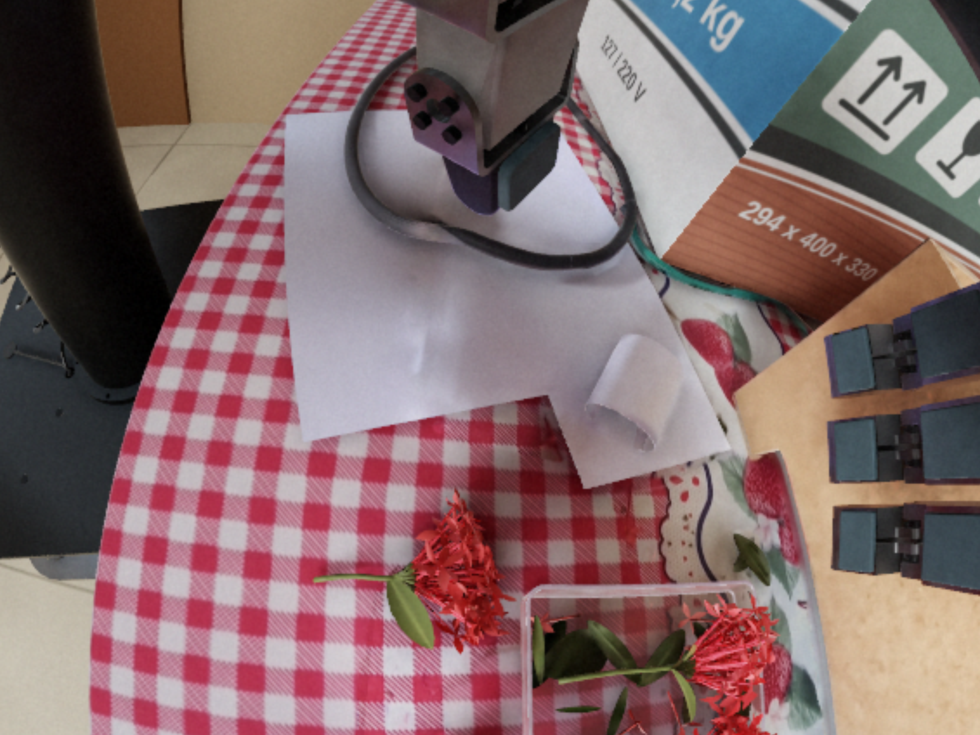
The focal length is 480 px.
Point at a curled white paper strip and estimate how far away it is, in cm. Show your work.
Position in the image: (651, 390)
Endpoints: (601, 373), (669, 407)
Size in the image = sqrt((669 - 601)**2 + (407 - 373)**2) = 76 px
Real size ~ 3.7 cm
Distance = focal length * real size / size in the image = 480 * 3.7 / 76 = 23.4 cm
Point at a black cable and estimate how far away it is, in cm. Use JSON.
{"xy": [522, 257], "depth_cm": 23.8}
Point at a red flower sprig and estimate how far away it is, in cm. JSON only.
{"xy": [422, 583], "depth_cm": 16.5}
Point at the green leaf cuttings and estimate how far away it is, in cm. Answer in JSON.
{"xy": [592, 645], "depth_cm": 17.8}
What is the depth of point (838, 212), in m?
0.248
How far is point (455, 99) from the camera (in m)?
0.072
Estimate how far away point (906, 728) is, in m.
0.145
